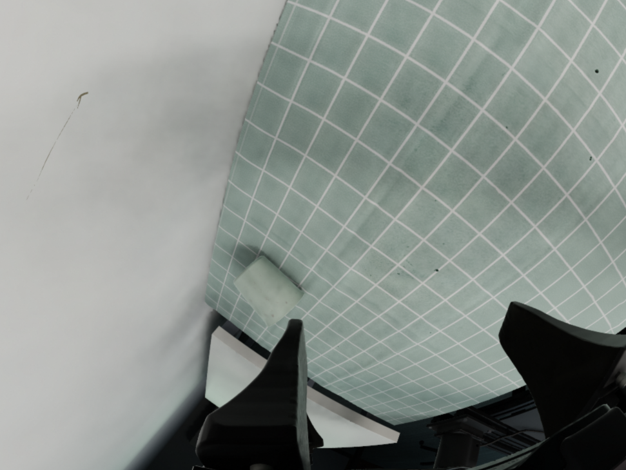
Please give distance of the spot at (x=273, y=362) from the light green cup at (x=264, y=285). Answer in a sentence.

A string stretched from the spot at (x=273, y=362) to the light green cup at (x=264, y=285) would measure 28.7 cm.

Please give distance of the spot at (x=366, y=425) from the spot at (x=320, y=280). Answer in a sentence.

A string stretched from the spot at (x=366, y=425) to the spot at (x=320, y=280) would measure 52.6 cm.

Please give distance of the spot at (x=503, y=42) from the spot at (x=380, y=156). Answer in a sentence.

A string stretched from the spot at (x=503, y=42) to the spot at (x=380, y=156) would measure 16.0 cm.

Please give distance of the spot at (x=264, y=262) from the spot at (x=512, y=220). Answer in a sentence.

A string stretched from the spot at (x=264, y=262) to the spot at (x=512, y=220) would measure 31.1 cm.

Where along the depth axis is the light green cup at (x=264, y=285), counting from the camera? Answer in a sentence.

From the viewpoint of this photo, the light green cup at (x=264, y=285) is 36.0 cm away.

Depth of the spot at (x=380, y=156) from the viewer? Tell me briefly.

The spot at (x=380, y=156) is at a depth of 25.3 cm.

